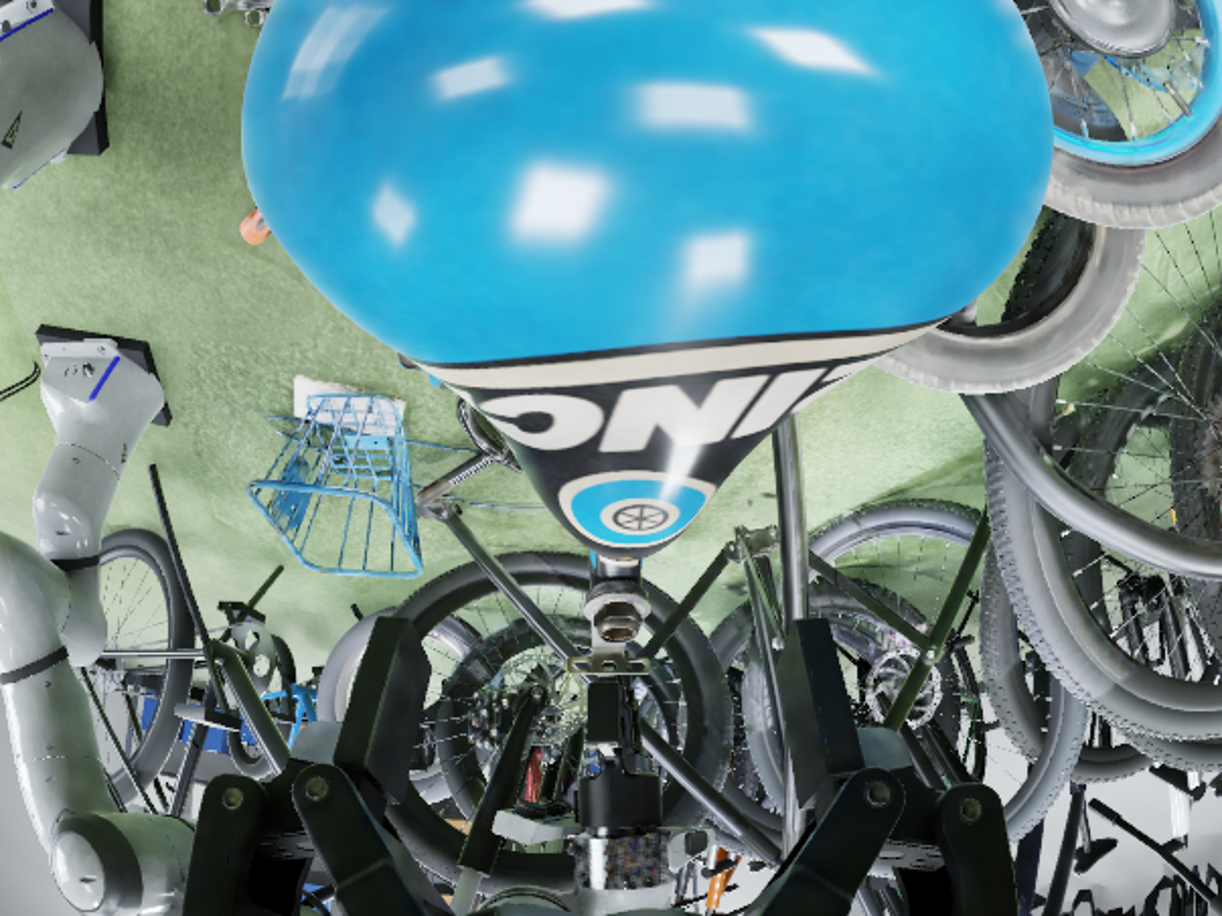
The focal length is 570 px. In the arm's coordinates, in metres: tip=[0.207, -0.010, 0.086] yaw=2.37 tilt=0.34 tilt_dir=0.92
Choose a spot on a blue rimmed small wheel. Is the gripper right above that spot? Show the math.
Blue rimmed small wheel: pixel (1184, 167)
Going straight down, the gripper lands at: (599, 514)
Gap right in the picture ≈ 0.383 m
Gap up in the picture ≈ 0.067 m
Picture right, in the arm's axes = (cos(yaw), sin(yaw)) = (cos(2.37), sin(2.37)) = (-0.717, 0.697)
Picture up, in the arm's axes = (-sin(yaw), cos(yaw)) = (-0.697, -0.717)
Move = gap right × picture right + gap up × picture up = 0.383 × (-0.717, 0.697) + 0.067 × (-0.697, -0.717) = (-0.321, 0.219) m
New position = tip + move = (0.207, -0.010) + (-0.321, 0.219) = (-0.114, 0.209) m
Length of the move = √((-0.321)² + 0.219²) = 0.389 m
Lined up (within 0.02 m)? 0.389 ≥ 0.02, so no
